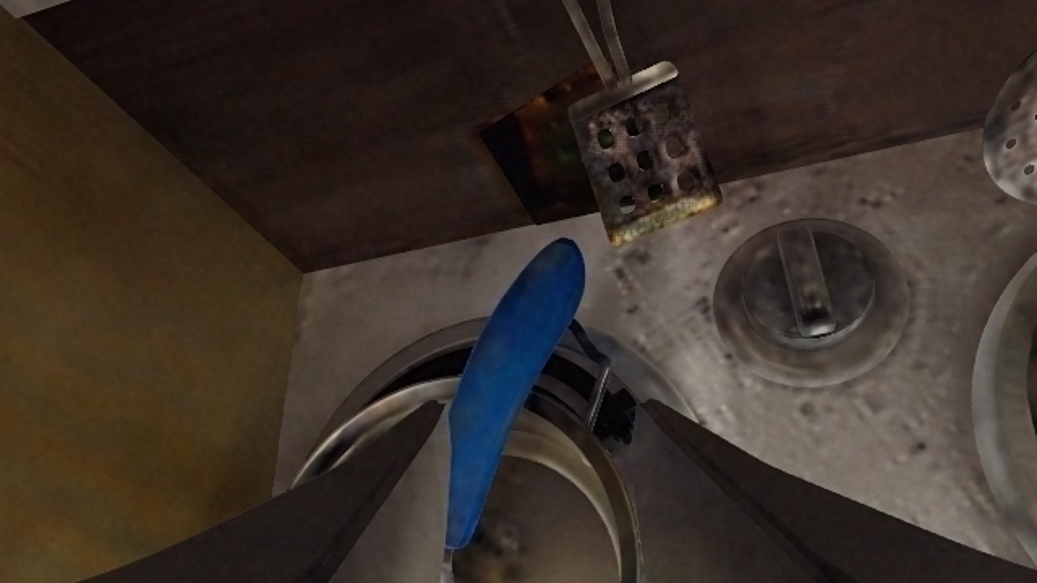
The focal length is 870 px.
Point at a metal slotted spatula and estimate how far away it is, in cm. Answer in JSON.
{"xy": [637, 86], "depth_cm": 18.9}
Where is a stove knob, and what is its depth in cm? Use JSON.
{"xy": [810, 305], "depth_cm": 23.5}
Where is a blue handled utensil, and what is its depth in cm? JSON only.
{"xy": [480, 433], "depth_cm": 21.0}
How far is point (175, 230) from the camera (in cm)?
26.8
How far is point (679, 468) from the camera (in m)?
0.088
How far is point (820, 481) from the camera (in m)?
0.232
